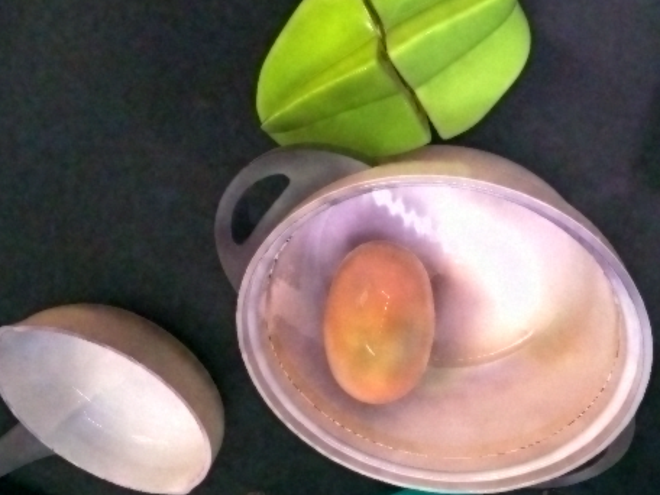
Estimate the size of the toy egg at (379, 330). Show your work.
Real span ≈ 5.8 cm
Edges: (379, 240), (379, 403)
Span in pixels = 403 − 240 = 163 px
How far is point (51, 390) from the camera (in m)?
0.25
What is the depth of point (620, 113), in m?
0.14
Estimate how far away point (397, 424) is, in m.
0.18
